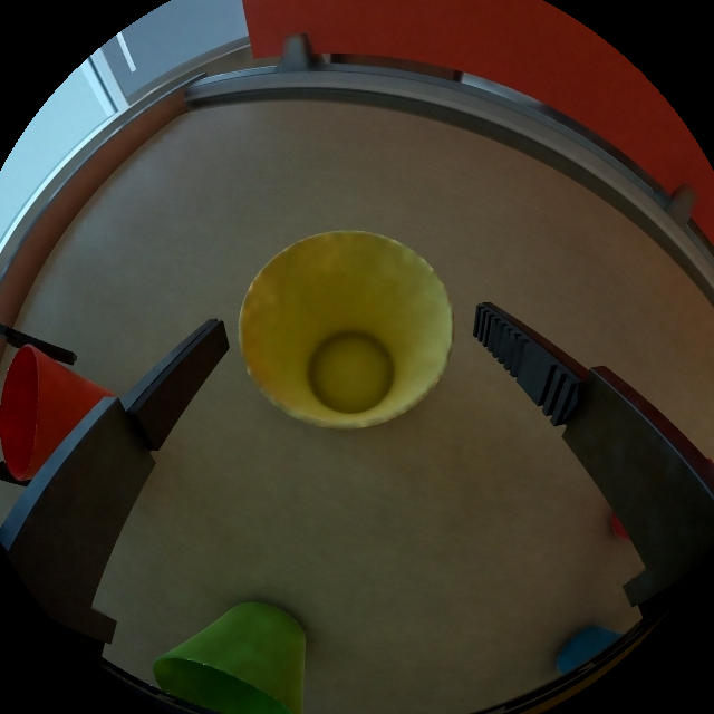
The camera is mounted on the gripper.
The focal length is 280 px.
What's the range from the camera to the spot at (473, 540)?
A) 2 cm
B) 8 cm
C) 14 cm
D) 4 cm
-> C)
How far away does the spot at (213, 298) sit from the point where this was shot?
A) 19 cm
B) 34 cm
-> A)
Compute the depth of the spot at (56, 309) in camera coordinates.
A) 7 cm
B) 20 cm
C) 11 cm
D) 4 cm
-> B)
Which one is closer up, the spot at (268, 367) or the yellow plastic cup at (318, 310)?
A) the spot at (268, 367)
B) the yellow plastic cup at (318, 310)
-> A)
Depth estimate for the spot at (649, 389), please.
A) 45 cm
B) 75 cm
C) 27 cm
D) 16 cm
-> D)
